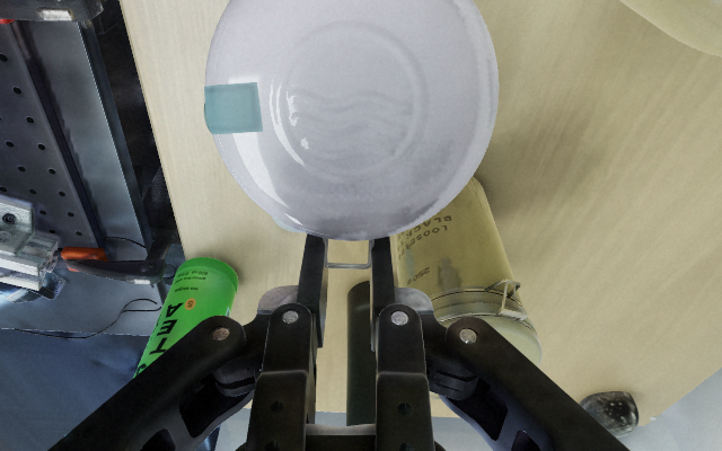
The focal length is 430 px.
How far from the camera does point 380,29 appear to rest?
0.128 metres

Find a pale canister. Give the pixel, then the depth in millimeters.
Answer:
[343,102], 134 millimeters

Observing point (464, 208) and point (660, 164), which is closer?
point (464, 208)

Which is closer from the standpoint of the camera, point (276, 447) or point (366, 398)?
point (276, 447)

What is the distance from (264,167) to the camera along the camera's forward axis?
0.140 metres

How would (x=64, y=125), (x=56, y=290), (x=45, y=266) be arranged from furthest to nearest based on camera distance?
(x=56, y=290), (x=45, y=266), (x=64, y=125)

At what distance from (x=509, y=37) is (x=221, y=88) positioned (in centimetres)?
24.7

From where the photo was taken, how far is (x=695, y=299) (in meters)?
0.513

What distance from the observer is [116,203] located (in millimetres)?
427

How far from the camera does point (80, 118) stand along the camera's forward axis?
365 millimetres

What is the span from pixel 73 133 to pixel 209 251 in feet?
0.531

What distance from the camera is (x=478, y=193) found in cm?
37.1

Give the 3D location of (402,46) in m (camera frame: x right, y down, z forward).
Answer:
(0.012, -0.054, 0.129)

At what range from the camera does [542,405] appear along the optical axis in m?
0.099

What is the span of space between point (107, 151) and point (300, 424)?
1.250 ft

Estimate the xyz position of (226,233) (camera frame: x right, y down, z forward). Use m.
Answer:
(-0.137, 0.009, 0.439)

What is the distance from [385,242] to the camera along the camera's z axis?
15.4 centimetres

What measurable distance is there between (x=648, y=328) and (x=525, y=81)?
40.9 centimetres
